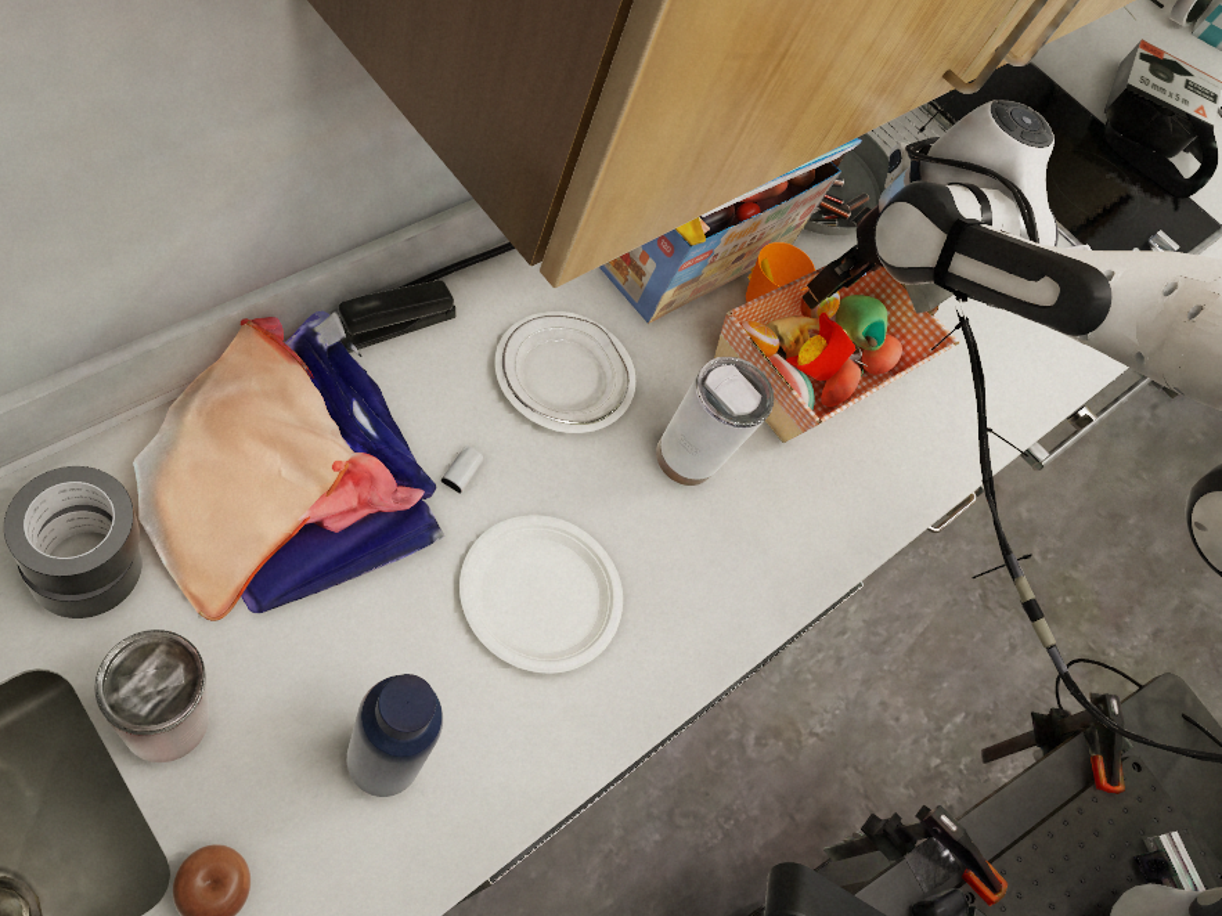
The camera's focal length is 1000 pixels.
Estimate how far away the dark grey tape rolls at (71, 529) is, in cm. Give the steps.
Actual size ≈ 12.2 cm
Opposite edges: (51, 470), (92, 592)
Apparent size = √((92 − 51)² + (592 − 470)²) = 129 px
Depth = focal length × actual size / apparent size = 1000 × 12.2 / 129 = 94.6 cm
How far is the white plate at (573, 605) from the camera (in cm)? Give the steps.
Actual size ≈ 17.9 cm
Opposite edges: (481, 534), (599, 653)
Apparent size = √((599 − 481)² + (653 − 534)²) = 168 px
Depth = focal length × actual size / apparent size = 1000 × 17.9 / 168 = 106.5 cm
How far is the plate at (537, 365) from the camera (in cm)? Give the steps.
Actual size ≈ 16.1 cm
Opposite edges: (502, 370), (628, 370)
Apparent size = 628 − 502 = 126 px
Depth = focal length × actual size / apparent size = 1000 × 16.1 / 126 = 127.8 cm
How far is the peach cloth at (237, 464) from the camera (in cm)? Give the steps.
Actual size ≈ 24.6 cm
Opposite edges: (159, 556), (313, 376)
Apparent size = √((313 − 159)² + (556 − 376)²) = 237 px
Depth = focal length × actual size / apparent size = 1000 × 24.6 / 237 = 103.8 cm
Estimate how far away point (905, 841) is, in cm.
108.4
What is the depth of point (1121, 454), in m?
2.53
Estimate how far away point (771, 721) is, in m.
1.99
